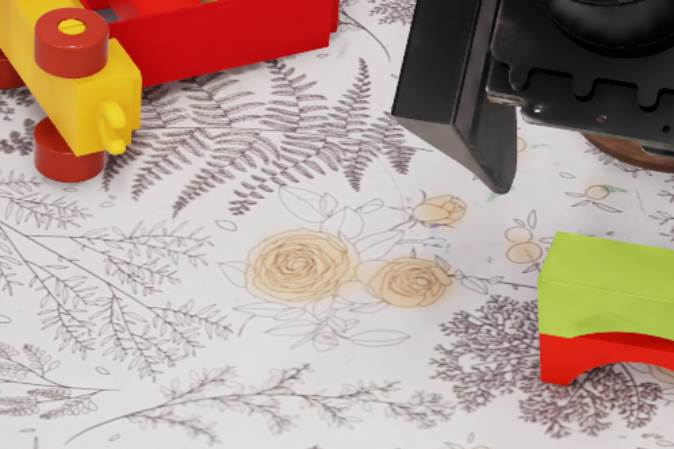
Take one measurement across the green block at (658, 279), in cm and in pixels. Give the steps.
Actual size ≈ 3.0 cm
Edge pixels: (649, 335), (663, 249)
Size in the image = √((663 - 649)² + (335 - 249)²) = 87 px
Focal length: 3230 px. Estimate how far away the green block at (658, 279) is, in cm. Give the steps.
Distance from the camera = focal length · actual size / size in the image = 3230 · 3.0 / 87 = 111.4 cm
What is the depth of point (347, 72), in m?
1.240
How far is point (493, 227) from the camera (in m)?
1.169
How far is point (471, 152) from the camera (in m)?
1.022
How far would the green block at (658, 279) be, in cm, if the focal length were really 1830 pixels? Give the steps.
Distance from the camera = focal length · actual size / size in the image = 1830 · 3.0 / 87 = 63.1 cm
